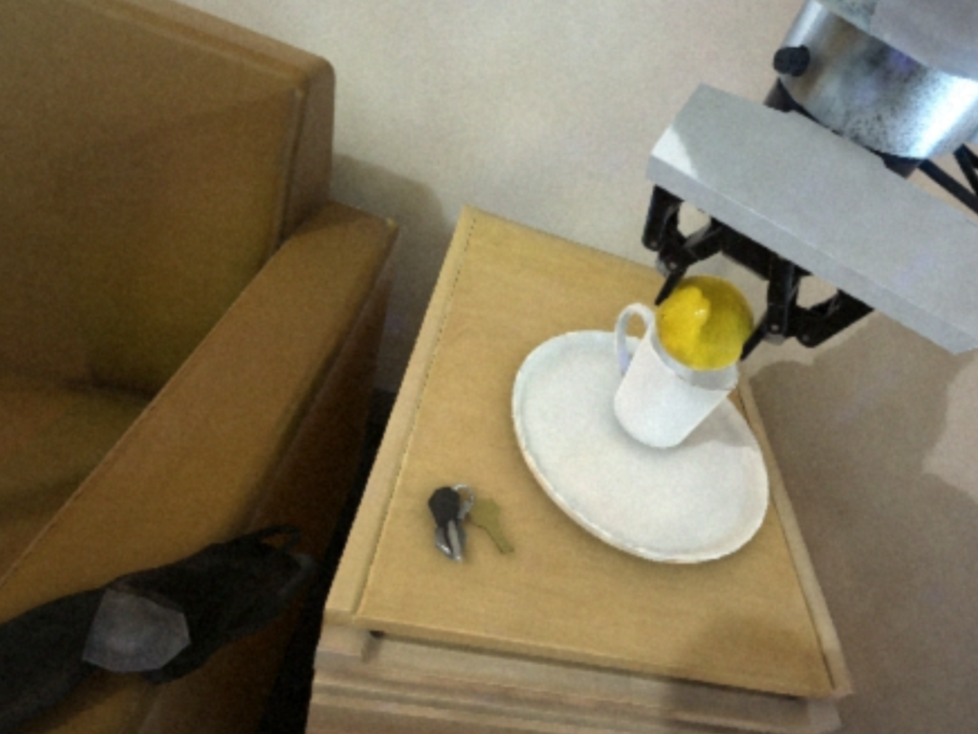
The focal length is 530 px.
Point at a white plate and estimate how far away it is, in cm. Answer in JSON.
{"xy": [570, 459], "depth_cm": 47.2}
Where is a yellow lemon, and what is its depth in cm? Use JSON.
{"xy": [714, 337], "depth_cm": 34.6}
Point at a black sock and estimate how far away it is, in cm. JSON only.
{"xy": [238, 580], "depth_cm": 35.9}
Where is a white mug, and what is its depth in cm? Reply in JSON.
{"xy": [662, 414], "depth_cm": 47.3}
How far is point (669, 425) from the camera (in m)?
0.481
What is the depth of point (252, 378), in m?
0.472
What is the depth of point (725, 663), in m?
0.394
